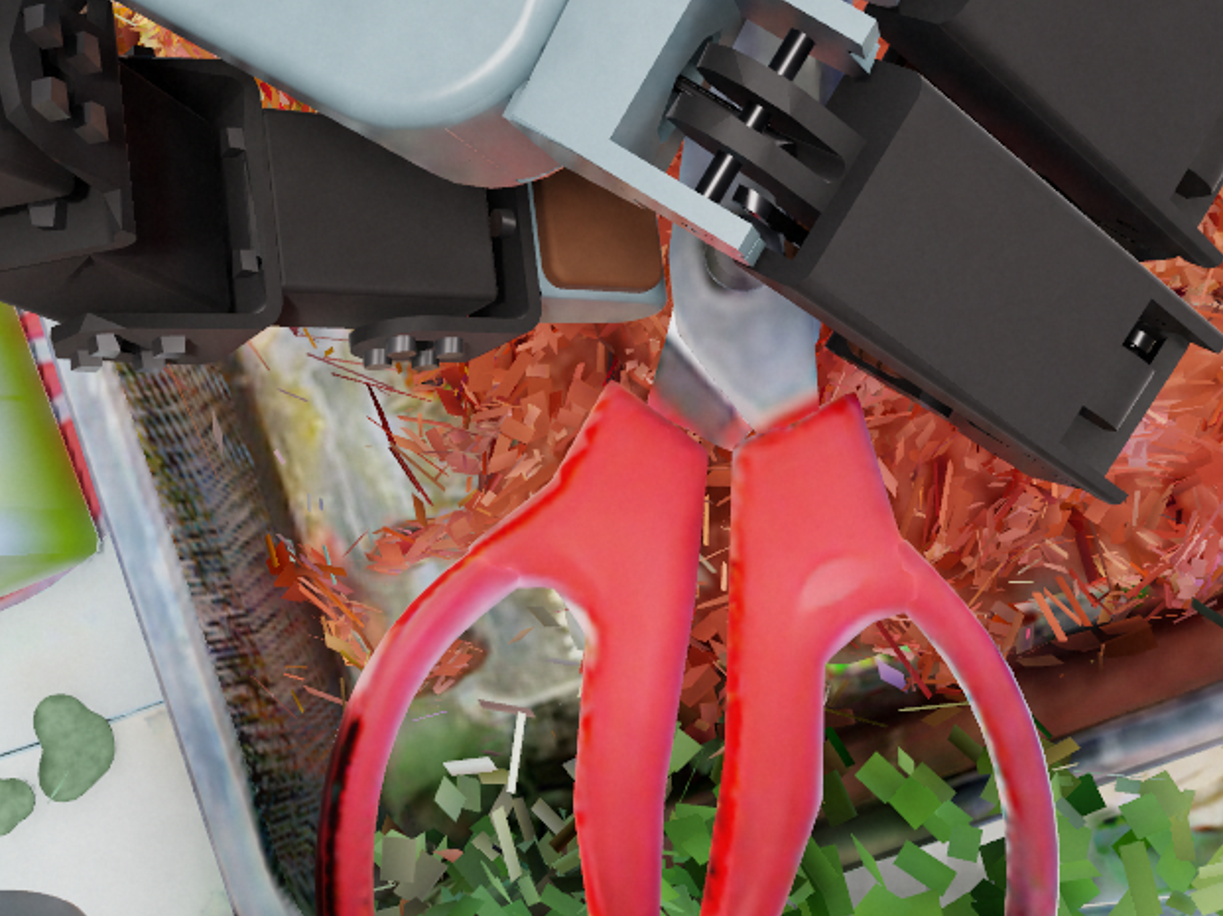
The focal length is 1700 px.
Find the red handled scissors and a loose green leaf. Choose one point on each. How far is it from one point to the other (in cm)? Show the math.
Red handled scissors: pixel (810, 509), depth ≈ 23.6 cm
Loose green leaf: pixel (54, 721), depth ≈ 37.7 cm
Gap in the image plane ≈ 16.1 cm
Depth gap = 37.7 - 23.6 = 14.1 cm
Straight-line distance = √(gap in the image plane² + depth gap²) = √(16.1² + 14.1²) = 21.4 cm
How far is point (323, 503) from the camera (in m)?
0.373
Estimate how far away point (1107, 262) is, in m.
0.162
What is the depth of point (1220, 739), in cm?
31.5
